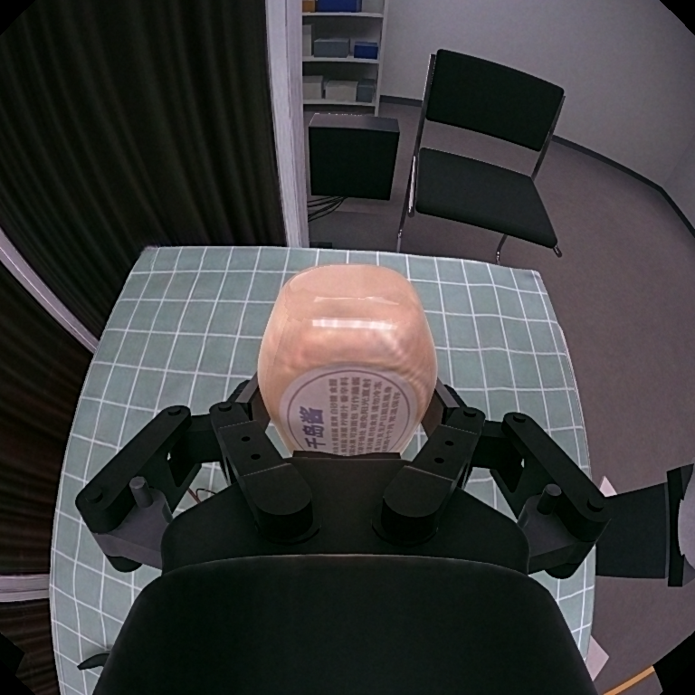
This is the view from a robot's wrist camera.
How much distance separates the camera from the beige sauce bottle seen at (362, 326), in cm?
approx. 9.3 cm
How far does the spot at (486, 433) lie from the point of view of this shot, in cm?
approx. 10.4 cm
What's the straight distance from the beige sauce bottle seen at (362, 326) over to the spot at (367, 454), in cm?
approx. 3.7 cm
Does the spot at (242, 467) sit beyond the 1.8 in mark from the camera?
yes
